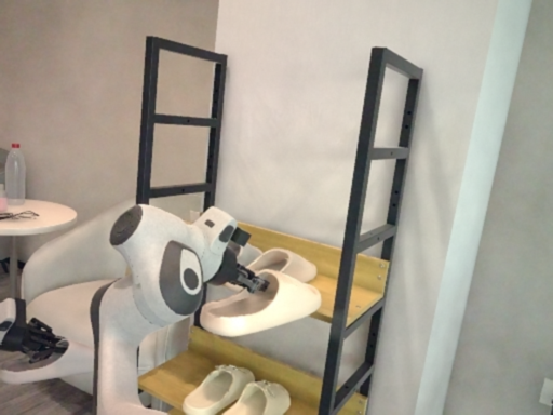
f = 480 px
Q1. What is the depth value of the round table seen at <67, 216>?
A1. 240 centimeters

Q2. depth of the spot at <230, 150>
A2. 143 centimeters

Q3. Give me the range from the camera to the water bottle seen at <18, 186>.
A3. 246 centimeters

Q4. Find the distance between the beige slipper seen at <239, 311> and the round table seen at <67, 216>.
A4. 182 centimeters

